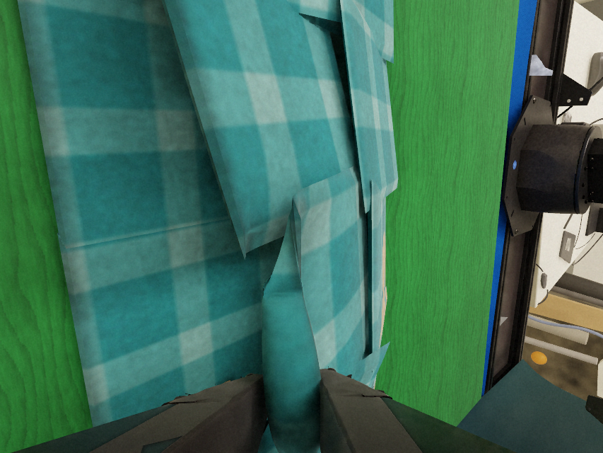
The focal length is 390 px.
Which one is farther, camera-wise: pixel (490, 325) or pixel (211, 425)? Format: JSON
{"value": "pixel (490, 325)"}
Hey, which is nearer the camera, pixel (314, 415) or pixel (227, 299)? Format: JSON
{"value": "pixel (314, 415)"}
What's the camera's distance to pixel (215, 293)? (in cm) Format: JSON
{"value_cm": 16.0}
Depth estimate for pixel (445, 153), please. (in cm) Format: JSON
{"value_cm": 27.8}
